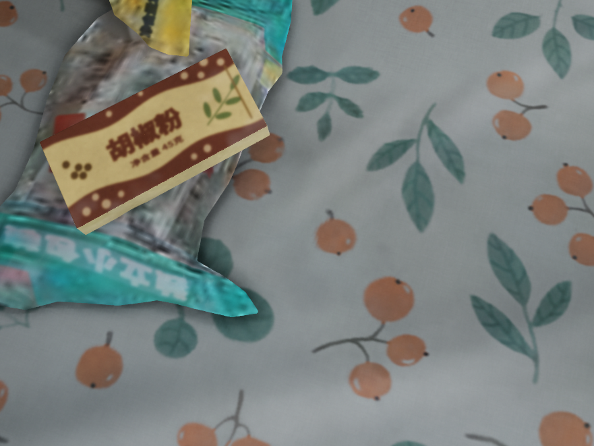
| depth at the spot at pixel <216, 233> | 19 in |
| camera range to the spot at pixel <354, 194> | 20 in |
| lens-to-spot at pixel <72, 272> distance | 18 in |
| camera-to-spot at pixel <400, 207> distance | 20 in |
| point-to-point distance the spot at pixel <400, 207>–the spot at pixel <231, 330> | 5 in |
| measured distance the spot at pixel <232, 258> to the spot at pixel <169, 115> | 4 in |
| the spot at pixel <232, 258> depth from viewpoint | 19 in |
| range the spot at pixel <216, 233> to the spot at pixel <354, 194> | 3 in |
